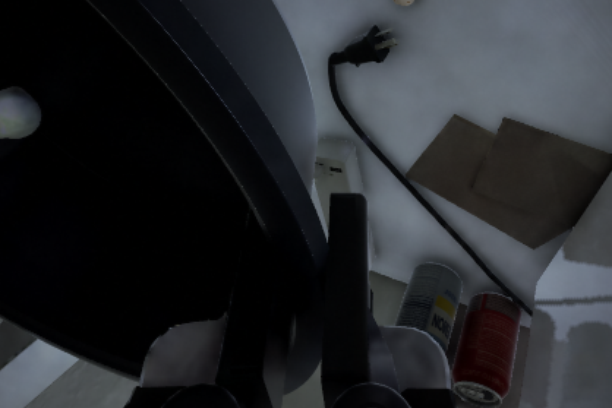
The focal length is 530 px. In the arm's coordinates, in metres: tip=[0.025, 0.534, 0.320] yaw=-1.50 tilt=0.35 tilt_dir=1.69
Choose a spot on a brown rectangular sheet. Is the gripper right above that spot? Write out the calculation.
Brown rectangular sheet: at (444, 173)
Where the gripper would land: above the picture
Error right in the picture: about -0.014 m
Error up in the picture: about -0.308 m
Picture right, in the arm's axes = (cos(yaw), sin(yaw)) = (cos(-1.50), sin(-1.50)) = (0.071, -0.997)
Picture up, in the arm's axes = (-sin(yaw), cos(yaw)) = (0.997, 0.071)
Move = error right * picture right + error up * picture up = -0.014 * (0.071, -0.997) + (-0.308) * (0.997, 0.071) = (-0.308, -0.008) m
New position = tip + move = (0.025, 0.534) + (-0.308, -0.008) = (-0.283, 0.526) m
Length of the move = sqrt((-0.308)^2 + (-0.008)^2) = 0.308 m
Lined up (within 0.02 m)? 0.308 >= 0.02, so no
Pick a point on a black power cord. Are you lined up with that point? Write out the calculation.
Black power cord: at (365, 48)
Where the gripper would land: above the picture
Error right in the picture: about -0.094 m
Error up in the picture: about -0.164 m
Picture right, in the arm's axes = (cos(yaw), sin(yaw)) = (cos(-1.50), sin(-1.50)) = (0.071, -0.997)
Picture up, in the arm's axes = (-sin(yaw), cos(yaw)) = (0.997, 0.071)
Move = error right * picture right + error up * picture up = -0.094 * (0.071, -0.997) + (-0.164) * (0.997, 0.071) = (-0.170, 0.082) m
New position = tip + move = (0.025, 0.534) + (-0.170, 0.082) = (-0.145, 0.616) m
Length of the move = sqrt((-0.170)^2 + 0.082^2) = 0.189 m
Lined up (within 0.02 m)? 0.189 >= 0.02, so no
